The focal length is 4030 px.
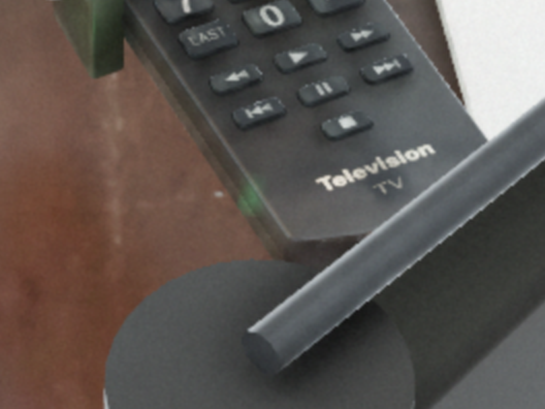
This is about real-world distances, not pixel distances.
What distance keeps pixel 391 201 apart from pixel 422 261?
0.431 meters

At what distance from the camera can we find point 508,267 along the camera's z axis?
1.179 feet

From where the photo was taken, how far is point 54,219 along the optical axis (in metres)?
0.929

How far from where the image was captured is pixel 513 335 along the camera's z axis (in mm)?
357

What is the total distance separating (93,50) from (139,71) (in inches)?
5.06

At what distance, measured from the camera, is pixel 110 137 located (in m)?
0.945

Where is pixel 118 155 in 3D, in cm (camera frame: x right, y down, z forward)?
(-3.6, -1.1, 94.2)

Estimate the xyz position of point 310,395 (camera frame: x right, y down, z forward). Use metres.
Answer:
(0.003, 0.016, 0.336)

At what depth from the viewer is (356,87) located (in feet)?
2.658

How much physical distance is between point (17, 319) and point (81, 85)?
0.234 feet

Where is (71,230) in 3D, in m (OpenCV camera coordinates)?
(-0.046, 0.006, 0.927)

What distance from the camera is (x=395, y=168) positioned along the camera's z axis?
797mm

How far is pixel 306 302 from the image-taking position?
0.335 meters

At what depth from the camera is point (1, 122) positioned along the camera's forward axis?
3.108 feet

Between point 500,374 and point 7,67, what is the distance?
0.607m

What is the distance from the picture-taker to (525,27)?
0.961m
